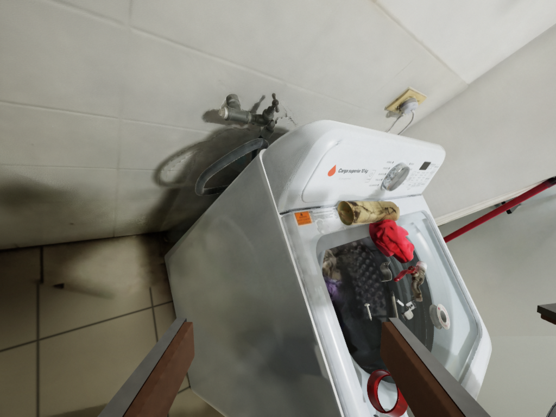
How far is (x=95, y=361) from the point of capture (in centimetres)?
86.9

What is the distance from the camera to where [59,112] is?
16.91 inches

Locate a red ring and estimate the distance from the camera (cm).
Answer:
(374,398), 35.3 cm

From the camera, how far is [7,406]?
72.4cm

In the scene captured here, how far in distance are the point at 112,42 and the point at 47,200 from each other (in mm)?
562

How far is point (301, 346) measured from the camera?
39.9 cm

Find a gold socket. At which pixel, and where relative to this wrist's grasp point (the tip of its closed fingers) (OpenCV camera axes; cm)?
[391,107], offset (35.6, -37.1, 64.2)

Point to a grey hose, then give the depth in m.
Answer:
(214, 190), 0.620 m

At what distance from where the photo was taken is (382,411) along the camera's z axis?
323 mm

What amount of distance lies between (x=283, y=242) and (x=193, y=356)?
32.3cm

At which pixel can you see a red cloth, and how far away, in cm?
(398, 247), 53.1 cm

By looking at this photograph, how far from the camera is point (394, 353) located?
0.08 metres

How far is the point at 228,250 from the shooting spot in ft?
1.91

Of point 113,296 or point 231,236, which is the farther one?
point 113,296

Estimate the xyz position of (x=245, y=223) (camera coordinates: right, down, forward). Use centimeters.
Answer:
(-7.0, 3.2, 50.4)

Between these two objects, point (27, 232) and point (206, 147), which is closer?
point (206, 147)

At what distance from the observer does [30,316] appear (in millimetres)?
828

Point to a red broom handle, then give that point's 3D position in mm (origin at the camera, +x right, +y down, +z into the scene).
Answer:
[487,217], at (865, 37, 958)

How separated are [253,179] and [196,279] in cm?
49.3

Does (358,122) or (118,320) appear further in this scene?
(118,320)

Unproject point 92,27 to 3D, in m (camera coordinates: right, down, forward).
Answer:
(-0.263, -0.256, 0.329)

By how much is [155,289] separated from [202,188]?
2.580 feet

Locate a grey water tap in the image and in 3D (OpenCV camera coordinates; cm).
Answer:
(269,125), at (-2.1, -19.8, 55.0)
